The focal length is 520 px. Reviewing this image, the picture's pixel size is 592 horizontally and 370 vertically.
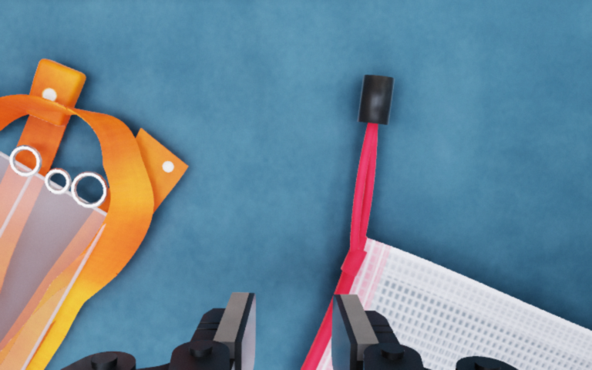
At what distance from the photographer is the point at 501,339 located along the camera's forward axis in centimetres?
20.6

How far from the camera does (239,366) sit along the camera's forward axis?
0.386ft

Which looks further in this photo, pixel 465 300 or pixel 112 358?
pixel 465 300

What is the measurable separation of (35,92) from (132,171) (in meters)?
0.044

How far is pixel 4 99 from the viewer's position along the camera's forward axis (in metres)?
0.180

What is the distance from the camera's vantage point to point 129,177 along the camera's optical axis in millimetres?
191

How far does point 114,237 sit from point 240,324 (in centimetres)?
8.9

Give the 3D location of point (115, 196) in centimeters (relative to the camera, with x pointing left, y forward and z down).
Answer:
(6.7, 19.1, 0.4)

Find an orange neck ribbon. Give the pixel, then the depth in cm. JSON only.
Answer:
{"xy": [146, 161], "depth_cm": 19.6}

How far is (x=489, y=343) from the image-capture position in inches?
8.10

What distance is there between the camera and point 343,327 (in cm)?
13.0

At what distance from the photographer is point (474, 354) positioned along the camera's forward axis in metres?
0.206

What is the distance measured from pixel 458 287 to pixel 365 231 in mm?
43

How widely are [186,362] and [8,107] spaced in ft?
0.426

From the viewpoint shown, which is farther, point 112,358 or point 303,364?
point 303,364

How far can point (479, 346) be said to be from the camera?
206mm

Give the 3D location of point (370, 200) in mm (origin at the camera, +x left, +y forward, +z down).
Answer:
(-28, 196, 6)
